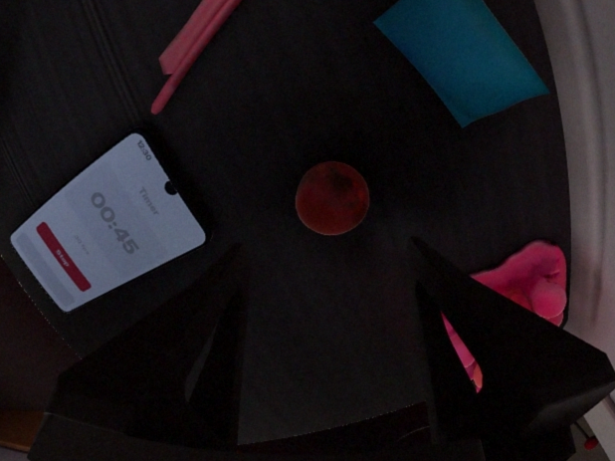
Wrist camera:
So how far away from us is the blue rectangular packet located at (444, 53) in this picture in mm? ~120 millimetres.
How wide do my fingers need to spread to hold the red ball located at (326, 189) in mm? ~32 millimetres.
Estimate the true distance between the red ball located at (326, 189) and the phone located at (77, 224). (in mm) ~144 millimetres.
